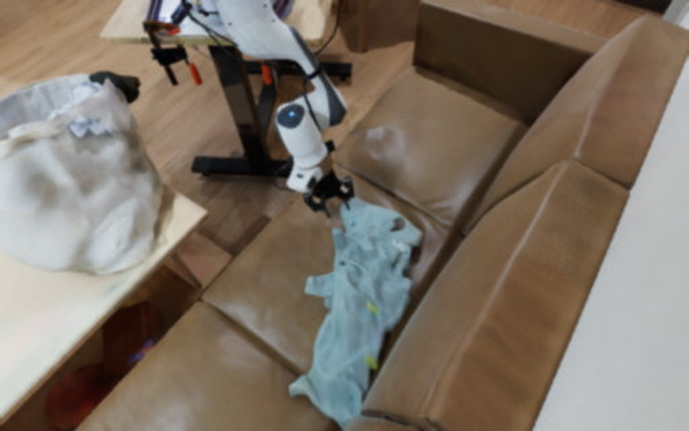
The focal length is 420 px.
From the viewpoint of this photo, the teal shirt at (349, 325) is 102.2 cm away.
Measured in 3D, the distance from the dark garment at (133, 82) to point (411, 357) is 105.0 cm.
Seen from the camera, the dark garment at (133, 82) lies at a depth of 119.6 cm.
